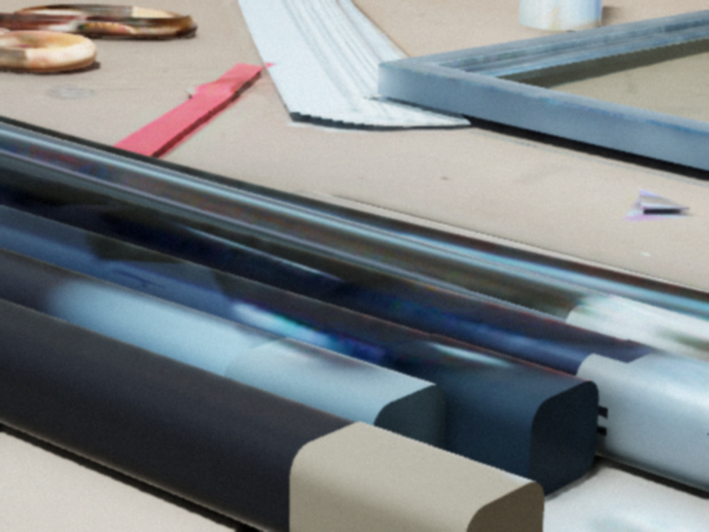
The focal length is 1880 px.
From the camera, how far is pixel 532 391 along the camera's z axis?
13.81 inches

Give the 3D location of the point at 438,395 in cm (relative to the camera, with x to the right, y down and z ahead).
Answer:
(1.6, 2.4, 35.6)

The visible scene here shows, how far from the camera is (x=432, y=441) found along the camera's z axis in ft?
1.173

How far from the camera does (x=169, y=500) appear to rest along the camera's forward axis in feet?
1.153

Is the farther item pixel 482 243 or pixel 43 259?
pixel 482 243

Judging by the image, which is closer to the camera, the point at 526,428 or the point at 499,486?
the point at 499,486

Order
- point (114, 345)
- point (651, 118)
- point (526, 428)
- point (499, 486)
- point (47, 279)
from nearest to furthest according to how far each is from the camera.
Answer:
1. point (499, 486)
2. point (526, 428)
3. point (114, 345)
4. point (47, 279)
5. point (651, 118)

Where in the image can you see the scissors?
(24, 28)

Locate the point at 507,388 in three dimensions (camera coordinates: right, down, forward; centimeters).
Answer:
(2.9, 2.3, 35.2)

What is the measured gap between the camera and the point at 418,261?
0.436 m

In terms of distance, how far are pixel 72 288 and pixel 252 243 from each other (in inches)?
2.06

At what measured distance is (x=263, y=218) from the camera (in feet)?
1.539

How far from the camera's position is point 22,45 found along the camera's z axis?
749 mm

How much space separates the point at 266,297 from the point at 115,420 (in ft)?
0.195

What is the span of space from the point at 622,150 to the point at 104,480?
0.295m

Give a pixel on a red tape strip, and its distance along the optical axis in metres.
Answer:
(201, 100), 0.676 metres

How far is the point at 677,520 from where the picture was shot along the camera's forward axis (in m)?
0.348

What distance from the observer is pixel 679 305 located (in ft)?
1.430

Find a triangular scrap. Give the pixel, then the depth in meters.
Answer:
[666, 202], 0.559 meters

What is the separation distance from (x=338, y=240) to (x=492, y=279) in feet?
0.151
